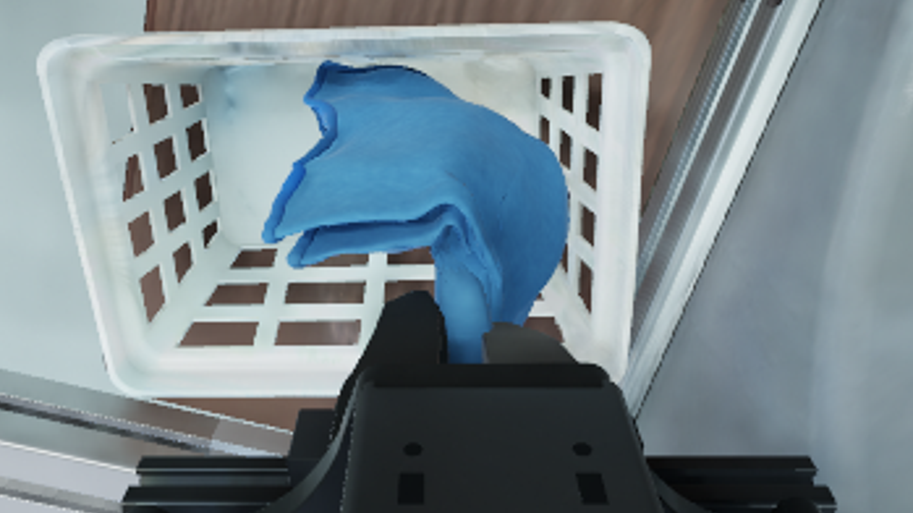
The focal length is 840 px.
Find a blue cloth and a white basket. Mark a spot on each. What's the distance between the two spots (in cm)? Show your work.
Blue cloth: at (490, 213), depth ≈ 17.1 cm
White basket: at (511, 61), depth ≈ 26.1 cm
Offset across the image ≈ 5.4 cm
Depth offset = 26.1 - 17.1 = 9.0 cm
Distance = √(offset across the image² + depth offset²) = √(5.4² + 9.0²) = 10.5 cm
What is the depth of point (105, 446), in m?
0.292
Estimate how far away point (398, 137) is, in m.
0.184
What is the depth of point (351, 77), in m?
0.239
